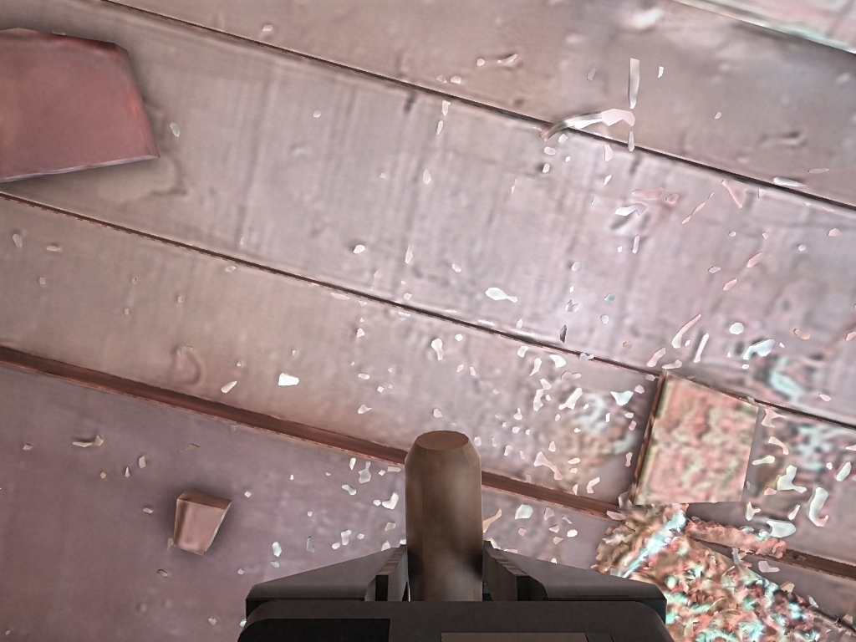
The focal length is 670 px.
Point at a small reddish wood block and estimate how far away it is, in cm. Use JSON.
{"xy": [194, 506], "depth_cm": 28.2}
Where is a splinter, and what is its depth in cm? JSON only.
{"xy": [563, 121], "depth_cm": 27.1}
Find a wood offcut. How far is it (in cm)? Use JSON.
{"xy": [713, 442], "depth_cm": 28.4}
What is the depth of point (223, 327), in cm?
28.9
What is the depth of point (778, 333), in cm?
28.4
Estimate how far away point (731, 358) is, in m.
0.286
